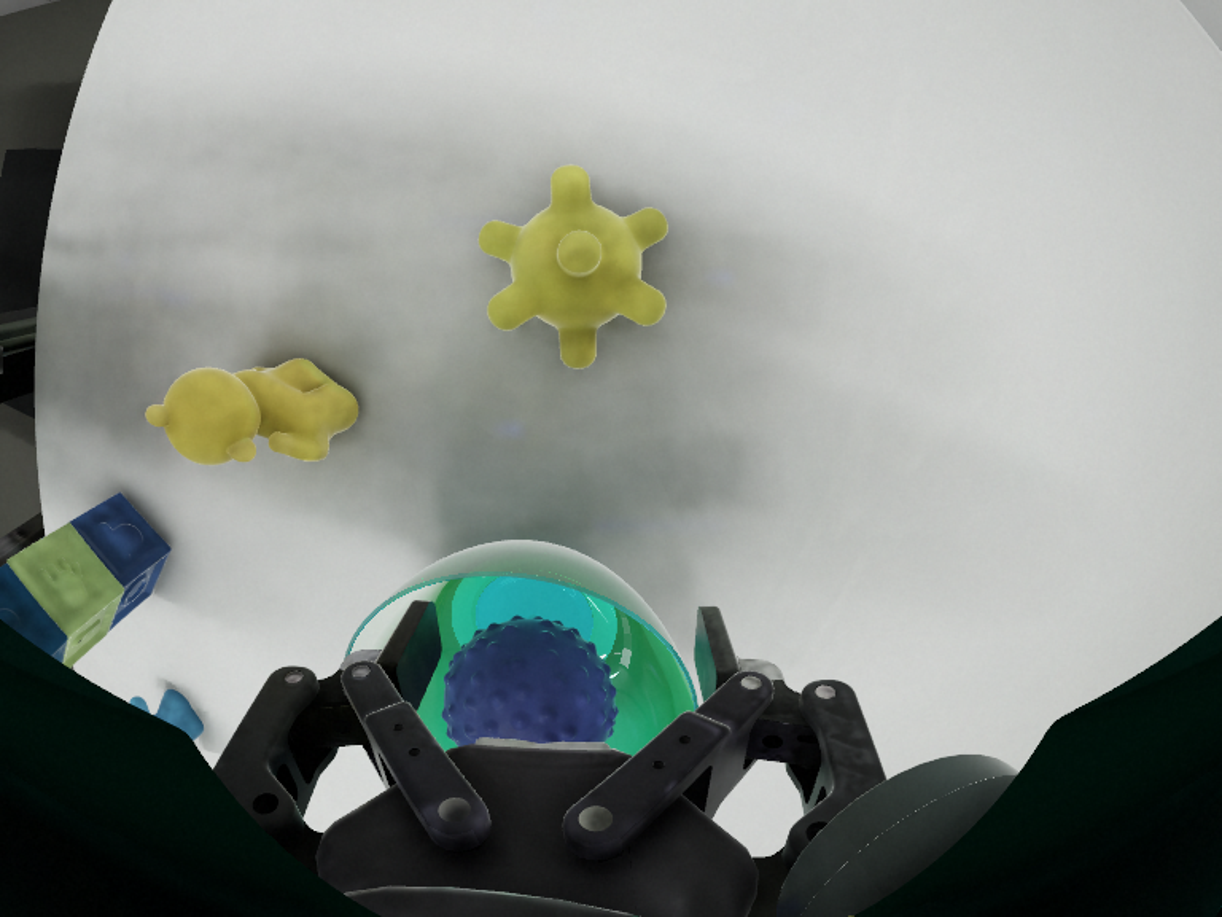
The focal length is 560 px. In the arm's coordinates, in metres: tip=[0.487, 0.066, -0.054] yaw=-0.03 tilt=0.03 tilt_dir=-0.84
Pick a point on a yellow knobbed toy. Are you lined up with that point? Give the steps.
Yellow knobbed toy: at (589, 242)
Where the gripper would land: (571, 562)
Error right in the picture ≈ 0.009 m
Error up in the picture ≈ 0.119 m
Picture right, in the arm's axes = (cos(yaw), sin(yaw)) = (cos(-0.03), sin(-0.03)) = (1.000, -0.030)
Picture up, in the arm's axes = (-sin(yaw), cos(yaw)) = (0.030, 1.000)
Move = error right × picture right + error up × picture up = 0.009 × (1.000, -0.030) + 0.119 × (0.030, 1.000) = (0.013, 0.119) m
Target = tip + move = (0.487, 0.066) + (0.013, 0.119) = (0.500, 0.185) m
Length of the move = √(0.013² + 0.119²) = 0.120 m
Lined up (within 0.02 m)? 0.120 ≥ 0.02, so no
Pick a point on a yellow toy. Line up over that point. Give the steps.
Yellow toy: at (193, 408)
Where the gripper would land: (571, 562)
Error right in the picture ≈ -0.147 m
Error up in the picture ≈ 0.071 m
Picture right, in the arm's axes = (cos(yaw), sin(yaw)) = (cos(-0.03), sin(-0.03)) = (1.000, -0.030)
Picture up, in the arm's axes = (-sin(yaw), cos(yaw)) = (0.030, 1.000)
Move = error right × picture right + error up × picture up = -0.147 × (1.000, -0.030) + 0.071 × (0.030, 1.000) = (-0.145, 0.075) m
Target = tip + move = (0.487, 0.066) + (-0.145, 0.075) = (0.342, 0.141) m
Length of the move = √((-0.145)² + 0.075²) = 0.163 m
Lined up already (within 0.02 m)? 0.163 ≥ 0.02, so no
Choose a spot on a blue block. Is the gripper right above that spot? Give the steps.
Blue block: at (129, 540)
Where the gripper would land: (571, 562)
Error right in the picture ≈ -0.274 m
Error up in the picture ≈ -0.016 m, after correcting for the viewing angle (in raw pixels, the point is above the landing spot)
Picture right, in the arm's axes = (cos(yaw), sin(yaw)) = (cos(-0.03), sin(-0.03)) = (1.000, -0.030)
Picture up, in the arm's axes = (-sin(yaw), cos(yaw)) = (0.030, 1.000)
Move = error right × picture right + error up × picture up = -0.274 × (1.000, -0.030) + (-0.016) × (0.030, 1.000) = (-0.274, -0.008) m
Target = tip + move = (0.487, 0.066) + (-0.274, -0.008) = (0.213, 0.058) m
Length of the move = √((-0.274)² + (-0.008)²) = 0.274 m
Lined up (within 0.02 m)? 0.274 ≥ 0.02, so no
